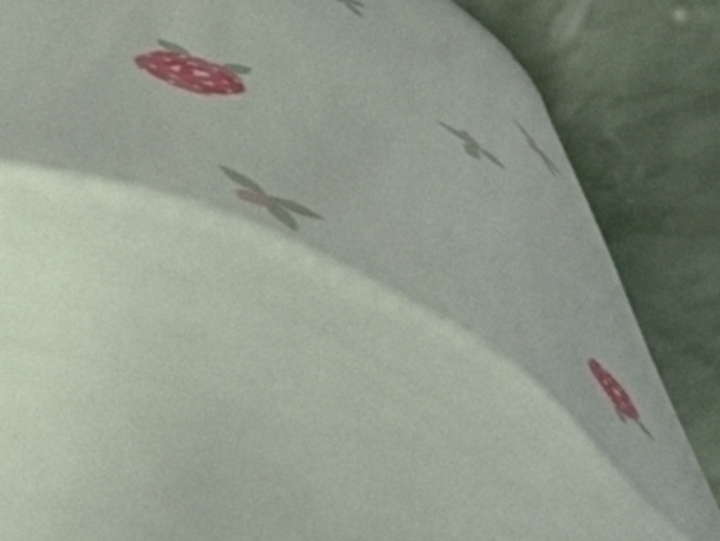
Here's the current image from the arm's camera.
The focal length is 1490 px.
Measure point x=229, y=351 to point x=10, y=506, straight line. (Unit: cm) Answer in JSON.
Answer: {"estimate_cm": 1.7}
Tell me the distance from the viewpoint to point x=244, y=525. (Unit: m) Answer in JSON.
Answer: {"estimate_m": 0.089}
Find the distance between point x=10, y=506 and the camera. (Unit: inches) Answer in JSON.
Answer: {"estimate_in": 3.5}
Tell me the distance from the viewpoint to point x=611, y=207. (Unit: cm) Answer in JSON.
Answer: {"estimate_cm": 20.3}
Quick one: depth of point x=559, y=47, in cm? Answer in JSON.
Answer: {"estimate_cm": 19.5}
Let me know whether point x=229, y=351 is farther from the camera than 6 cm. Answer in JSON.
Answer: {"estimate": true}
